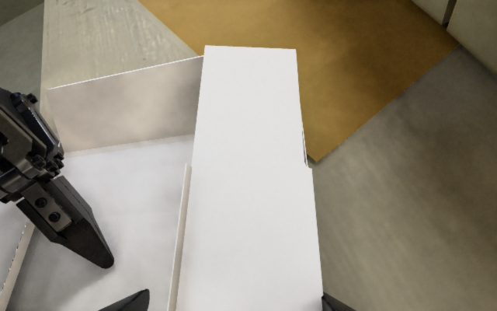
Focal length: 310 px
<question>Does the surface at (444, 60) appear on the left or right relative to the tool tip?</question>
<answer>Right.</answer>
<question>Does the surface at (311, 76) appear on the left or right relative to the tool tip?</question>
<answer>Right.</answer>
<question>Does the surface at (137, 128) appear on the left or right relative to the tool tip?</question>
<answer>Left.</answer>
